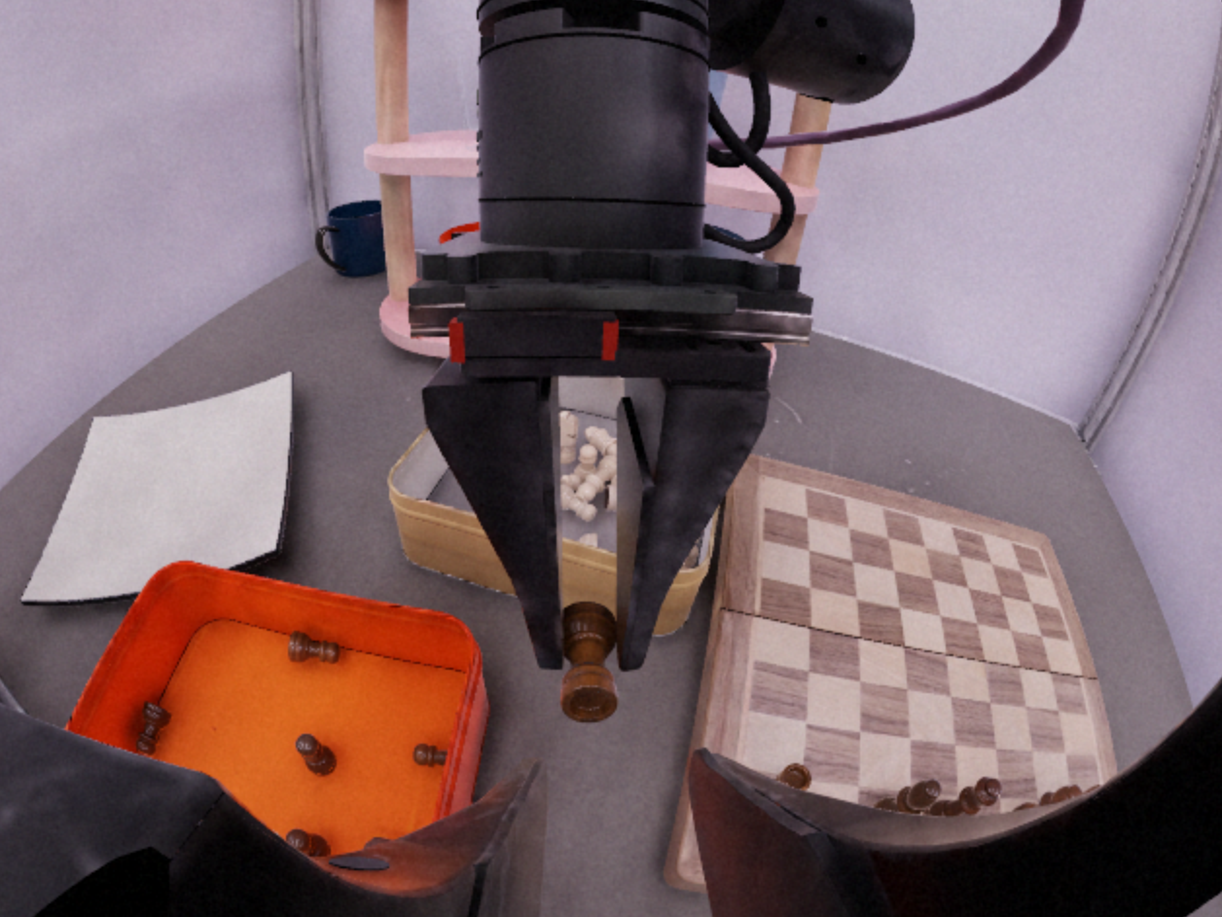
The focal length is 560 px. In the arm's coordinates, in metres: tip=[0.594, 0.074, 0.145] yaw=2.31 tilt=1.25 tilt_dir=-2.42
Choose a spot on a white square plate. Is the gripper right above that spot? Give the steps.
White square plate: at (228, 497)
Where the gripper would land: (574, 856)
Offset right in the picture ≈ -0.246 m
Offset up in the picture ≈ 0.202 m
Picture right, in the arm's axes = (cos(yaw), sin(yaw)) = (cos(2.31), sin(2.31)) = (-0.674, 0.739)
Picture up, in the arm's axes = (-sin(yaw), cos(yaw)) = (-0.739, -0.674)
Move = offset right × picture right + offset up × picture up = -0.246 × (-0.674, 0.739) + 0.202 × (-0.739, -0.674) = (0.017, -0.318) m
New position = tip + move = (0.594, 0.074) + (0.017, -0.318) = (0.611, -0.244) m
Distance to move = √(0.017² + (-0.318)²) = 0.318 m
Lined up (within 0.02 m)? 0.318 ≥ 0.02, so no
